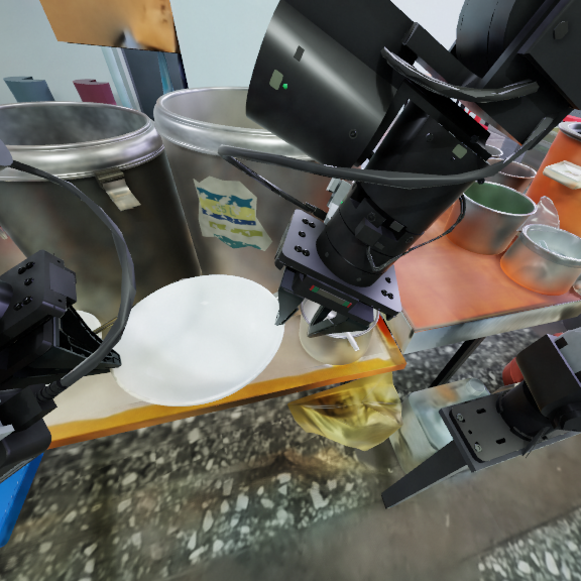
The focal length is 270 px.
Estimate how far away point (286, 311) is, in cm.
22.3
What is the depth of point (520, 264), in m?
0.585
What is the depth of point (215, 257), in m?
0.537
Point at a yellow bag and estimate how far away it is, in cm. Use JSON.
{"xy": [332, 412], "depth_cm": 57.0}
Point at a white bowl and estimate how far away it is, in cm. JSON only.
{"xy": [224, 315], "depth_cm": 35.5}
